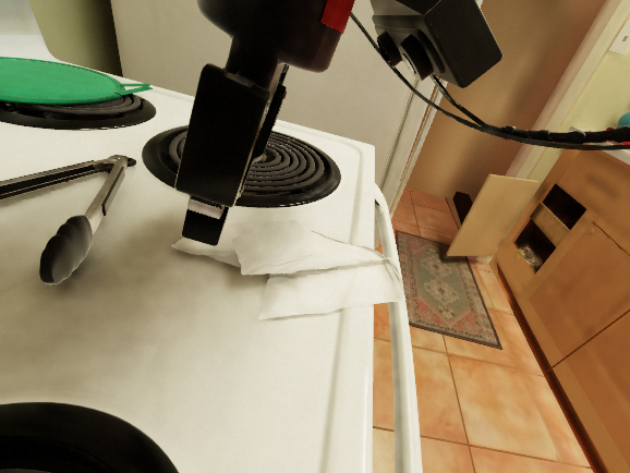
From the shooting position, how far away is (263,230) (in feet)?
0.79

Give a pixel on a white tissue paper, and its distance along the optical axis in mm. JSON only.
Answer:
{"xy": [303, 262], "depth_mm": 239}

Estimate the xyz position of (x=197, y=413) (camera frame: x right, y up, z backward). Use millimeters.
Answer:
(-58, -90, -165)

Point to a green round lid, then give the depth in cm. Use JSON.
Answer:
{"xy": [13, 74], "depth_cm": 43.8}

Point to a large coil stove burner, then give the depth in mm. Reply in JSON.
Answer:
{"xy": [264, 177], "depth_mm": 361}

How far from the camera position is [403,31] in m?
0.15

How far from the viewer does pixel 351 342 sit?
20.5 centimetres

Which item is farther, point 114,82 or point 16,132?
point 114,82

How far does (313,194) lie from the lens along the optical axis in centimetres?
35.9

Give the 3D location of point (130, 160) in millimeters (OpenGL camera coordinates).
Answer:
(-193, 82, -346)

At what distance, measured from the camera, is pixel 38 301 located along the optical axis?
203mm

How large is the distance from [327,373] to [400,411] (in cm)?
10.1

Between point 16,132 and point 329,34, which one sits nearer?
point 329,34

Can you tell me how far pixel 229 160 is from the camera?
0.14 meters

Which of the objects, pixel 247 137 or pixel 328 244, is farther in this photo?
pixel 328 244

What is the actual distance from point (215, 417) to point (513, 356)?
162.0cm

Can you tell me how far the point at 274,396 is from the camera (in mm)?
176

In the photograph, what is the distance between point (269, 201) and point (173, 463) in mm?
232

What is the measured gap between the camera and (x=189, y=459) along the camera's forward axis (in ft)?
0.49

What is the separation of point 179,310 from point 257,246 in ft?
0.21

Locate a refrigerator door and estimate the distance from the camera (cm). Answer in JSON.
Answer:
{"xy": [413, 113], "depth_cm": 70.6}
